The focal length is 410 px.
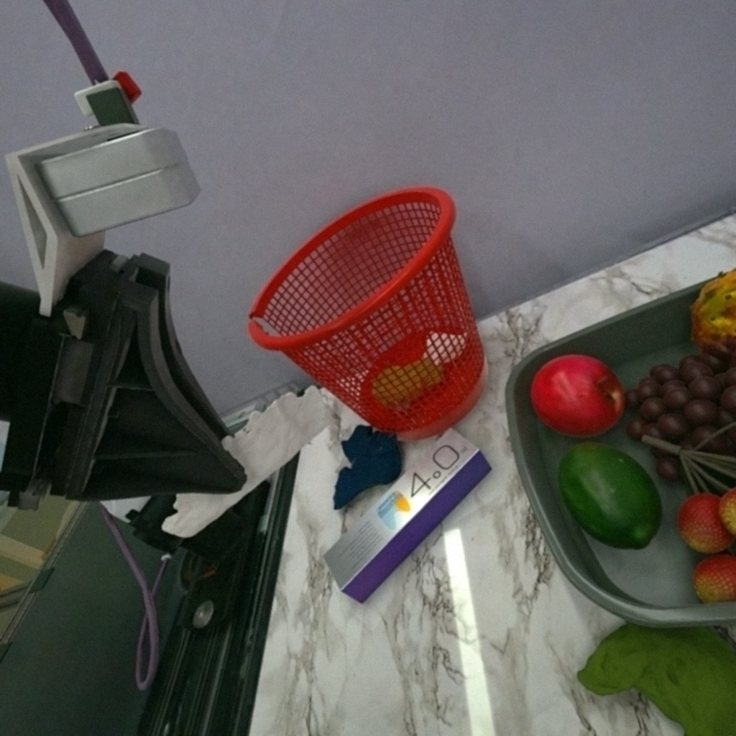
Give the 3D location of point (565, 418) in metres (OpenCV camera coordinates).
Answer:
(0.174, 0.045, 0.360)

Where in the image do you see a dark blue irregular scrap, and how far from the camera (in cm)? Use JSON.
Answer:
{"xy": [374, 456], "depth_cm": 50.2}

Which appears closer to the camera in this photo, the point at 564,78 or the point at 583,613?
the point at 583,613

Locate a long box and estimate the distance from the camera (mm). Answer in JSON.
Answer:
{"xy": [415, 490], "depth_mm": 414}

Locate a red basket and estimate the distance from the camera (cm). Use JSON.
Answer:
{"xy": [421, 424], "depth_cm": 51.9}

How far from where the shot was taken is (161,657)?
1.625 ft

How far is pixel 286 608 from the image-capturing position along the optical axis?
0.449m

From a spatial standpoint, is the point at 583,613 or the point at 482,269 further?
the point at 482,269

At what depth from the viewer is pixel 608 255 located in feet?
1.881

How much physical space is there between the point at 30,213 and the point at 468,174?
48.7 cm

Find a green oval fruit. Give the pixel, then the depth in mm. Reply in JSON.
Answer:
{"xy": [623, 507], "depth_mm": 288}

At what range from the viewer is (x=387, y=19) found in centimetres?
41.6

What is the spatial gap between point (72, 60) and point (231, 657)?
0.679 metres

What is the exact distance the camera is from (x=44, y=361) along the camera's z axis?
14.6cm

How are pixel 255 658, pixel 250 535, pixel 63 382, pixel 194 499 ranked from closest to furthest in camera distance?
pixel 63 382 → pixel 194 499 → pixel 255 658 → pixel 250 535

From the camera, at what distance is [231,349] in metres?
0.705

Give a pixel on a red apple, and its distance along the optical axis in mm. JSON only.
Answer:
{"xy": [573, 379], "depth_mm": 357}

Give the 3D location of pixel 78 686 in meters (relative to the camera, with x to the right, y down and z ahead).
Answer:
(-0.378, 0.416, 0.536)

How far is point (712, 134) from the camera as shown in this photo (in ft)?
1.537

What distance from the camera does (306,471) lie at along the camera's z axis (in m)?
0.581

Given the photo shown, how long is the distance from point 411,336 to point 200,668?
48.4cm

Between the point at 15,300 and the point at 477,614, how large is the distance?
379mm
